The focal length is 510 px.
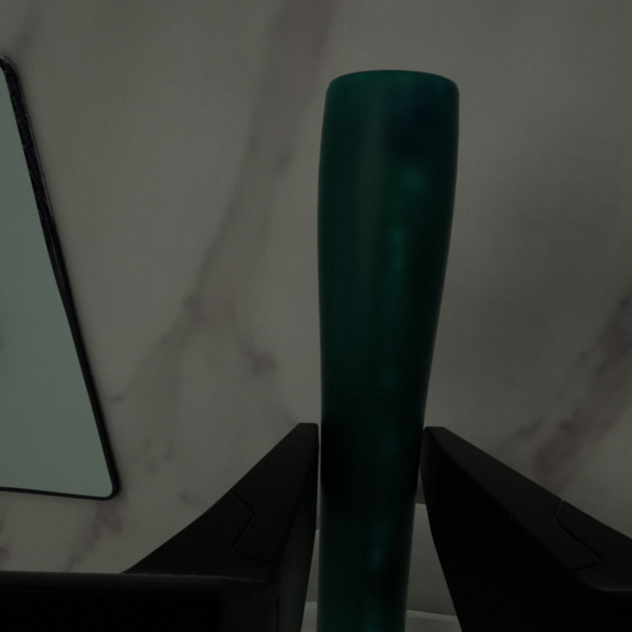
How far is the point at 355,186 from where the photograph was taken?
0.264 ft

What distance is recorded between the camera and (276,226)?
28.7 cm

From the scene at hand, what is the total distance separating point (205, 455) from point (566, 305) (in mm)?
237

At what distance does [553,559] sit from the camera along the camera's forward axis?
58 mm

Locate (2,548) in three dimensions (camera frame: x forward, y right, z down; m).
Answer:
(0.416, -0.254, 0.189)

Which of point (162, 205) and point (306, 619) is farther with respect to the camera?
point (162, 205)

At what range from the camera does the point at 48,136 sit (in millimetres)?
309

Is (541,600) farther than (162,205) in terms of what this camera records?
No

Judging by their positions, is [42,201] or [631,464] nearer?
[631,464]

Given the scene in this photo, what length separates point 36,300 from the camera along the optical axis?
0.336 metres

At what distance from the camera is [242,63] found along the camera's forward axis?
26.9 centimetres

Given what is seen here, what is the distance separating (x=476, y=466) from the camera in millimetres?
84

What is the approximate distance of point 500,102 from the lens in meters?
0.242

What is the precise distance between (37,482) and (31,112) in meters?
0.258

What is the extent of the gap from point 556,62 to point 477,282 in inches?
4.20

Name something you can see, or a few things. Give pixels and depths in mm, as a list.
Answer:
- teal handled utensil (415, 129): 77 mm

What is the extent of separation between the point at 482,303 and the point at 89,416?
0.874ft

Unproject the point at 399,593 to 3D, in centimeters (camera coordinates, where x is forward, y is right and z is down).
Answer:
(10.3, 1.7, 5.6)
